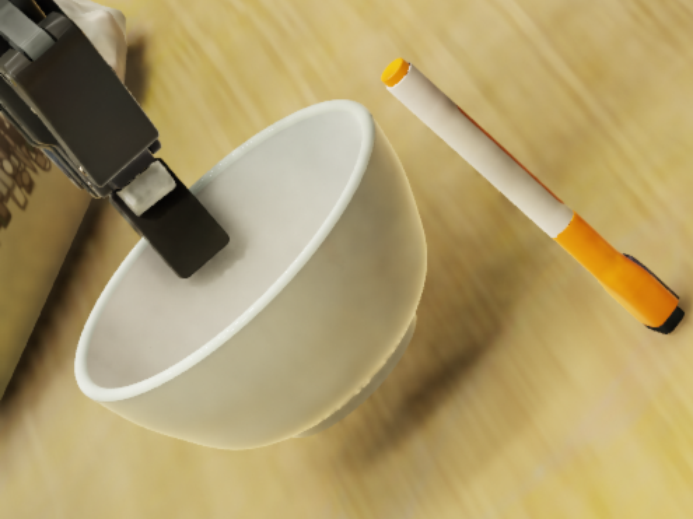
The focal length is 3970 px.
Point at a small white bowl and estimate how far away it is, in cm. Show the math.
Pixel: (242, 332)
Endpoints: (149, 429), (401, 163)
Apparent size = sqrt((401 - 149)**2 + (429 - 163)**2) = 366 px
Real size ~ 11.6 cm
Distance = focal length * real size / apparent size = 3970 * 11.6 / 366 = 125.8 cm
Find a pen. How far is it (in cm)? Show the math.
Pixel: (472, 147)
Endpoints: (388, 66), (565, 227)
Apparent size = sqrt((565 - 388)**2 + (227 - 66)**2) = 239 px
Real size ~ 7.4 cm
Distance = focal length * real size / apparent size = 3970 * 7.4 / 239 = 122.9 cm
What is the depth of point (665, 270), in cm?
124.2
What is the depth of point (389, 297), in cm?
125.3
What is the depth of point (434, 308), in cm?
135.5
